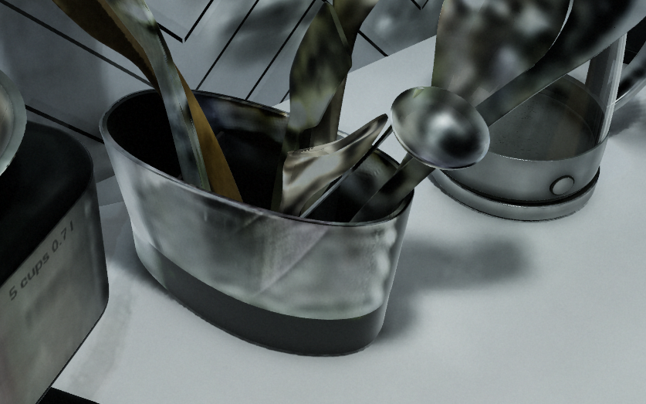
Input: Length of the straight line joining the small steel ladle at <428, 136> and the turner at <314, 58>?
A) 70 mm
B) 107 mm
Output: B
Input: need distance the surface at <520, 312> to the utensil at <327, 168>
A) 490 mm
B) 229 mm
Output: B
Input: Quick one: depth of the utensil at <327, 168>?
A) 561 mm
B) 1159 mm
Output: A
Input: Does the gap between the lens and the small steel ladle at <428, 136> exceed 1000 mm?
A) Yes
B) No
Output: B
Input: camera to the surface at <79, 106> distance pls
A) 737 mm
B) 404 mm
Output: A
Input: Guess how far the turner at <314, 58> is from the lens.
A) 606 mm
B) 319 mm
Output: A
Input: Has the surface at <52, 394> got more than 300 mm of space between it and the camera?
A) No
B) Yes
Output: B
